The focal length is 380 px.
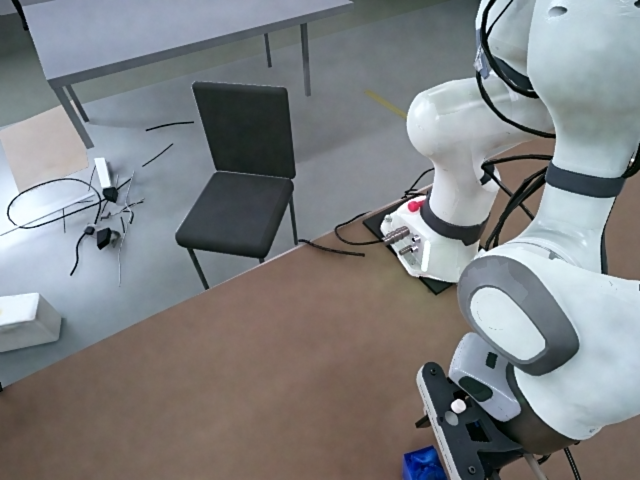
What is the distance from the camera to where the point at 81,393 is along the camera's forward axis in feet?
2.177

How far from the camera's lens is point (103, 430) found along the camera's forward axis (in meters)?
0.621

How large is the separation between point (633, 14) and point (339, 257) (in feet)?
2.165

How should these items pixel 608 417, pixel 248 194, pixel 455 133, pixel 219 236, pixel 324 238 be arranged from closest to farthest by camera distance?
pixel 608 417 < pixel 455 133 < pixel 324 238 < pixel 219 236 < pixel 248 194

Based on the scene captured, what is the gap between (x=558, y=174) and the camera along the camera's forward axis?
0.383 m

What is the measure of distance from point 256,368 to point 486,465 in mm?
396

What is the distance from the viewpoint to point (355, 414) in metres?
0.624

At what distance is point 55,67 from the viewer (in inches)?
63.27

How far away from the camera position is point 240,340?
2.367 ft

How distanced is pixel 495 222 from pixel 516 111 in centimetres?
41.9

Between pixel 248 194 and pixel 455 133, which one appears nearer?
pixel 455 133

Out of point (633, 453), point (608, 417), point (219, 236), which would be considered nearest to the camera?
point (608, 417)

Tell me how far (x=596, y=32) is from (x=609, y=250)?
765 mm

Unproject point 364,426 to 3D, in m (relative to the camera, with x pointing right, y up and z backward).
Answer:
(0.071, -0.299, -0.611)

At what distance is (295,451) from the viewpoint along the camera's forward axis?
0.590 m

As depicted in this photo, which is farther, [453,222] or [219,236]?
[219,236]

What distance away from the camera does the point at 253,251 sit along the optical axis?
1.297 m

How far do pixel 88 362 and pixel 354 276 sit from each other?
21.00 inches

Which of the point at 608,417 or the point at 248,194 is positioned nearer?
the point at 608,417

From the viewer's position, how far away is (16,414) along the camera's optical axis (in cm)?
64.3

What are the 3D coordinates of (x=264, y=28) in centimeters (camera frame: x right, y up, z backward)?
(-27.3, 104.0, -187.4)

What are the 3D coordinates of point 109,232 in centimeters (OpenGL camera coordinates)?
(-104.4, 3.7, -189.1)

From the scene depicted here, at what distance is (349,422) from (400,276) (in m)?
0.316
